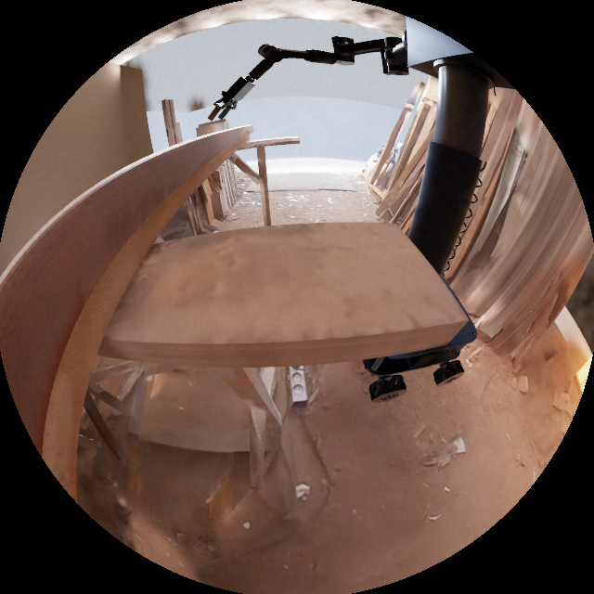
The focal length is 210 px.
Could you check which is nearer to the camera, the wooden plank at (69, 243) or point (340, 264)? -> wooden plank at (69, 243)
Of the white power strip at (303, 397) and the wooden board at (170, 318), which sits deeper in the scene? -> white power strip
how far point (451, 225) from the white power strip at (303, 397)
Use inches. Leave out the unit. -> 29.9
Which of these two is further from the camera: point (451, 225), point (340, 245)? -> point (451, 225)
